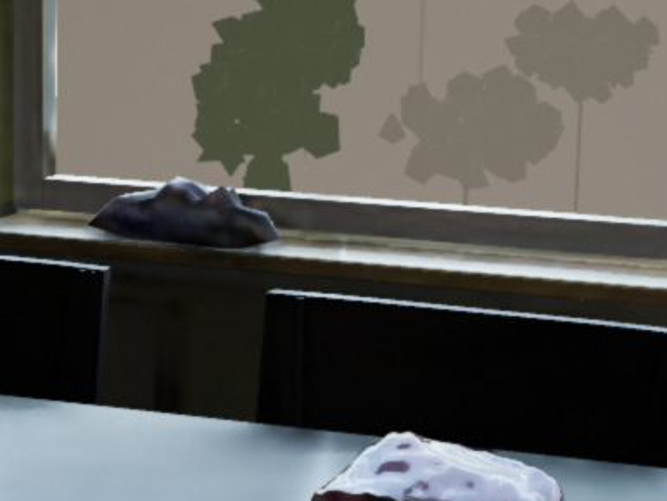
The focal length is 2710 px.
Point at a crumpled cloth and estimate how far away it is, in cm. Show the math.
Location: (192, 213)
Opposite edges: (108, 203), (270, 221)
Span in the image = √((270 − 108)² + (221 − 203)²) = 163 px
Real span ≈ 19.4 cm
Depth = focal length × real span ÷ span in the image = 2710 × 19.4 ÷ 163 = 322.5 cm
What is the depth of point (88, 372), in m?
2.68
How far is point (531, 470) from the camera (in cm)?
206.5
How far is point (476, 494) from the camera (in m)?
1.97
